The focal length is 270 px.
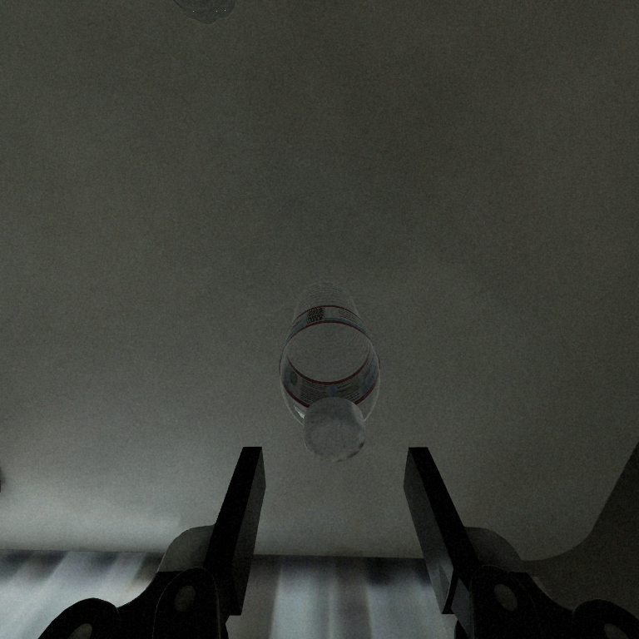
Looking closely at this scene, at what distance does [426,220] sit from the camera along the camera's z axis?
10.74 inches

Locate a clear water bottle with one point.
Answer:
(336,337)

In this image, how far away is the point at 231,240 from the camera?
11.01 inches

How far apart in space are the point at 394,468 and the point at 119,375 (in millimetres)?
378

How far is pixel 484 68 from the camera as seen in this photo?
233 millimetres

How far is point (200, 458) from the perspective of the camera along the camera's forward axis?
1.226 ft

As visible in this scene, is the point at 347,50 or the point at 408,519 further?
the point at 408,519

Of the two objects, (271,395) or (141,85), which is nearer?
(141,85)

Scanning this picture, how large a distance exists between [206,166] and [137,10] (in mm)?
119

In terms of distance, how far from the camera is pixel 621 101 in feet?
0.789

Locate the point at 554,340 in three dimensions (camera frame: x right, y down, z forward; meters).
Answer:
(0.272, 0.025, 0.316)

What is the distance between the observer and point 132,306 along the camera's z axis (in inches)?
11.92

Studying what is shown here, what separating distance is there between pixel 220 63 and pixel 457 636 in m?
0.359

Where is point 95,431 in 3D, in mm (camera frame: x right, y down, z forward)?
(-295, 147, 359)

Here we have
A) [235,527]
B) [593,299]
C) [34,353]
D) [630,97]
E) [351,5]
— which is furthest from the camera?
[34,353]

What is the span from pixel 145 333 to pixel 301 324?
232 millimetres

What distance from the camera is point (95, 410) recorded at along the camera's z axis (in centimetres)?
34.8

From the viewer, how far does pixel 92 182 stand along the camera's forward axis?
0.262m
